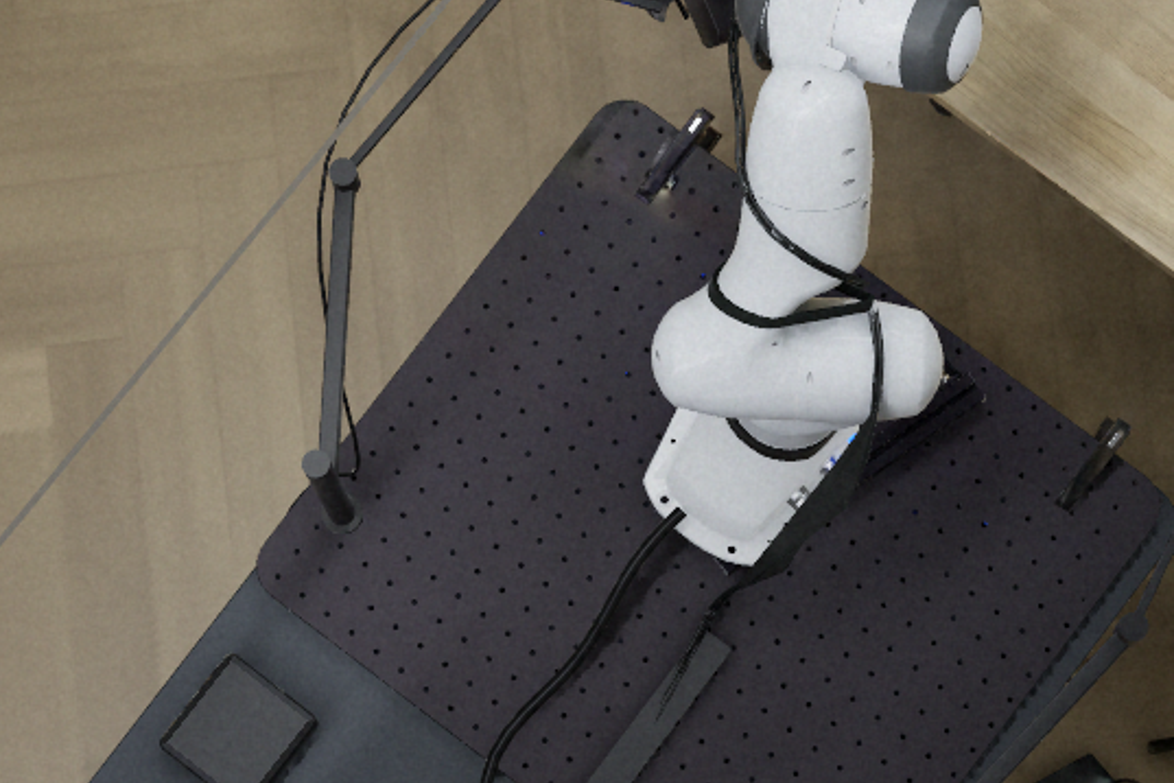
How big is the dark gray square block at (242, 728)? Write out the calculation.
Real span ≈ 11.6 cm
Opposite edges: (202, 780), (277, 684)
Span in pixels = √((277 − 202)² + (780 − 684)²) = 122 px
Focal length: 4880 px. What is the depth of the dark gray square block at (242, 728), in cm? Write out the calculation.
Distance = focal length × real span ÷ span in pixels = 4880 × 11.6 ÷ 122 = 464.0 cm
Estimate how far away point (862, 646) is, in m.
4.664
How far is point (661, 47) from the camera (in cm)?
558.3
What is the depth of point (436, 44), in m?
5.593
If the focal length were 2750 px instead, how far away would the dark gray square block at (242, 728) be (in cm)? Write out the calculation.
Distance = focal length × real span ÷ span in pixels = 2750 × 11.6 ÷ 122 = 261.5 cm
